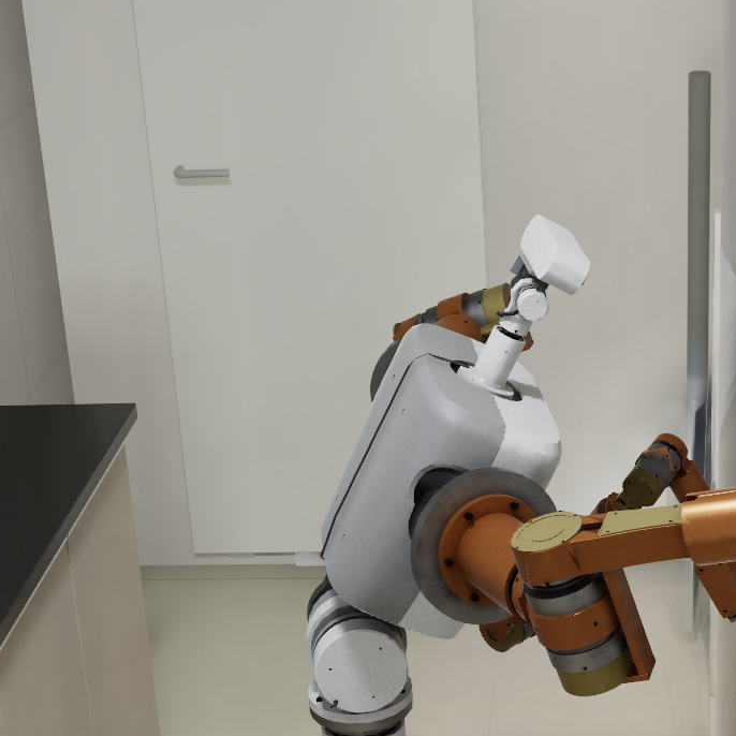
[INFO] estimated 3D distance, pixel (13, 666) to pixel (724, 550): 1.42m
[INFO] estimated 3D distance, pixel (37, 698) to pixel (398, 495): 1.07m
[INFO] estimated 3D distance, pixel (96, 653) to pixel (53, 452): 0.34m
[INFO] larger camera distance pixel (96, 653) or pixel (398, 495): pixel (96, 653)
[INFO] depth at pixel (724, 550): 1.78m
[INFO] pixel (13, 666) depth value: 2.91m
